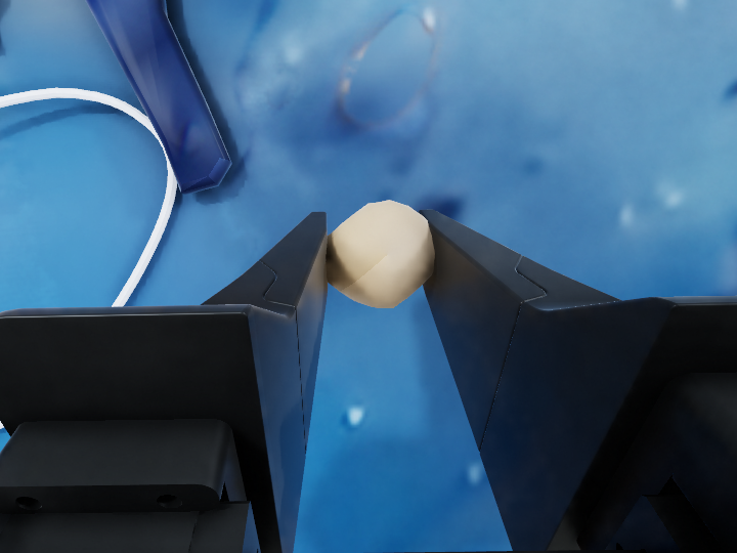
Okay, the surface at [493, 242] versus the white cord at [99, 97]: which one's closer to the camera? surface at [493, 242]
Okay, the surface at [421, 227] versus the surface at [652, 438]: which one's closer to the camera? surface at [652, 438]
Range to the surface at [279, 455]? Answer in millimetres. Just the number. 58
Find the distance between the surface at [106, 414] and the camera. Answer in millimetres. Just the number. 44
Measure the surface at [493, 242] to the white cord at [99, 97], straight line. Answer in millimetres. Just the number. 162
